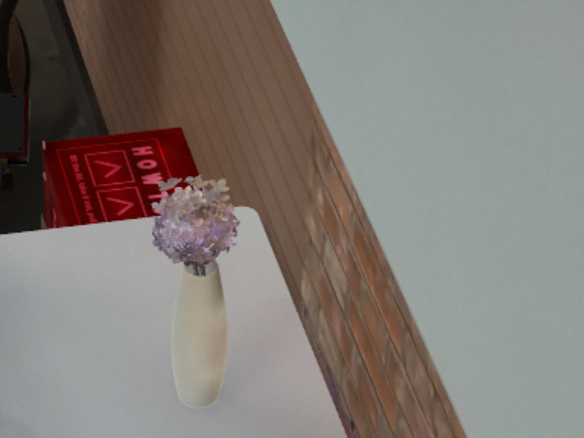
<question>Tell me how far into the scene point <130, 180> sits, measured from the camera. Report lengths in cm. Leave out the unit.</question>
<answer>454</answer>
<question>I'd like the distance from the camera to the tall white vase at <204, 309>. Report lengths in cm. Leave out the unit.</question>
<answer>364</answer>
<question>Find which of point <224, 373> and point <25, 58> lies farther from the camera.</question>
<answer>point <25, 58></answer>
